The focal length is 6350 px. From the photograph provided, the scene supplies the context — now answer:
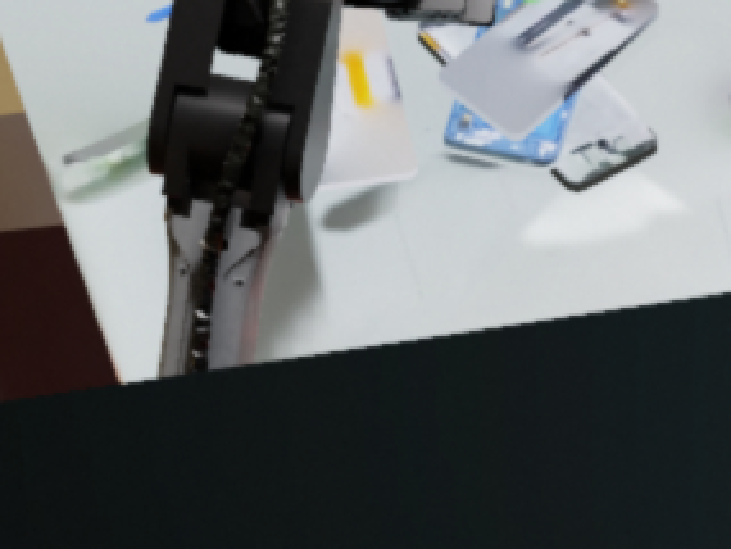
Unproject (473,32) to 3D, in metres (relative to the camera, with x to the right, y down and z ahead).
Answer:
(0.069, -0.156, 4.080)

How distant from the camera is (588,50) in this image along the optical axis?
4.044m

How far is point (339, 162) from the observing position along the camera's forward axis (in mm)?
4012

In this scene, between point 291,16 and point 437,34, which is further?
point 437,34

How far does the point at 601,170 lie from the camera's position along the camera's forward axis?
3.998 meters

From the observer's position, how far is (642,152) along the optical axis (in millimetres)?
4007

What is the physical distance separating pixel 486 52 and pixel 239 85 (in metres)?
0.514

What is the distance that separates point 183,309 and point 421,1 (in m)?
0.406

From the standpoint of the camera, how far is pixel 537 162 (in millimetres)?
3994

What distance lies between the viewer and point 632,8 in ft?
13.341

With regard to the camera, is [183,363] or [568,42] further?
[568,42]

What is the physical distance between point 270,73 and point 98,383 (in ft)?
2.211

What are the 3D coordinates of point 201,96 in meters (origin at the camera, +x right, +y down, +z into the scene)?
(-0.092, -0.100, 3.548)

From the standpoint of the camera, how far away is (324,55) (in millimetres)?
3536

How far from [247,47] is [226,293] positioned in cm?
14.0

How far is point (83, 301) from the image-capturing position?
4197 mm

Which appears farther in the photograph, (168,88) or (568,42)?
(568,42)
